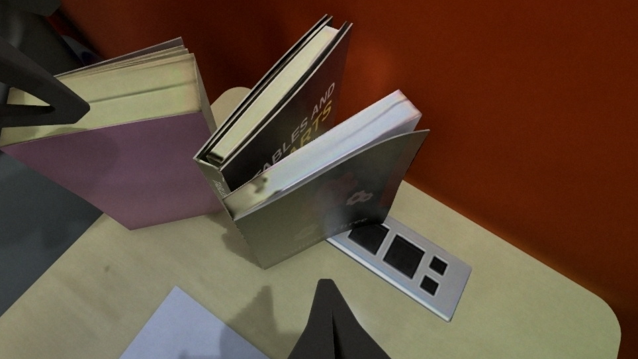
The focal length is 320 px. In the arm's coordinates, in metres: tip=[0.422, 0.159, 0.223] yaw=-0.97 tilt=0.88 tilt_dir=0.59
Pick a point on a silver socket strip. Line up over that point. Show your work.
Silver socket strip: pixel (390, 245)
Where the gripper would land: (307, 304)
Offset right in the picture ≈ 0.096 m
Offset up in the picture ≈ 0.063 m
Picture right, in the arm's axes = (cos(yaw), sin(yaw)) = (cos(-0.97), sin(-0.97)) = (0.565, -0.825)
Picture up, in the arm's axes = (-sin(yaw), cos(yaw)) = (0.825, 0.565)
Move = offset right * picture right + offset up * picture up = 0.096 * (0.565, -0.825) + 0.063 * (0.825, 0.565) = (0.106, -0.044) m
New position = tip + move = (0.422, 0.159) + (0.106, -0.044) = (0.528, 0.115) m
Distance to move = sqrt(0.106^2 + (-0.044)^2) = 0.115 m
Lined up already (within 0.02 m)? 0.115 >= 0.02, so no
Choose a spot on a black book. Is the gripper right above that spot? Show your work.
Black book: pixel (378, 146)
Where the gripper would land: (307, 304)
Offset right in the picture ≈ 0.039 m
Offset up in the picture ≈ 0.089 m
Picture right, in the arm's axes = (cos(yaw), sin(yaw)) = (cos(-0.97), sin(-0.97)) = (0.565, -0.825)
Picture up, in the arm's axes = (-sin(yaw), cos(yaw)) = (0.825, 0.565)
Move = offset right * picture right + offset up * picture up = 0.039 * (0.565, -0.825) + 0.089 * (0.825, 0.565) = (0.095, 0.018) m
New position = tip + move = (0.422, 0.159) + (0.095, 0.018) = (0.517, 0.177) m
Distance to move = sqrt(0.095^2 + 0.018^2) = 0.097 m
Lined up (within 0.02 m)? 0.097 >= 0.02, so no
